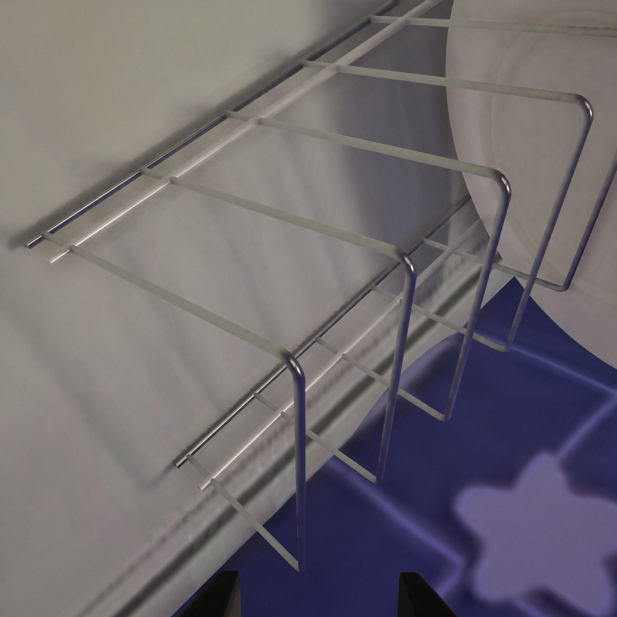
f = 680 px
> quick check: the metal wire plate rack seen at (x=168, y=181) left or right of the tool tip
My answer: left.
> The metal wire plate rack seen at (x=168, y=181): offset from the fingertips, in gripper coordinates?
Shift 0.045m left, 0.051m up and 0.113m forward.
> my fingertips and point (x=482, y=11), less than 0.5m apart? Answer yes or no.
yes
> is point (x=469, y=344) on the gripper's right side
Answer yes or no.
yes
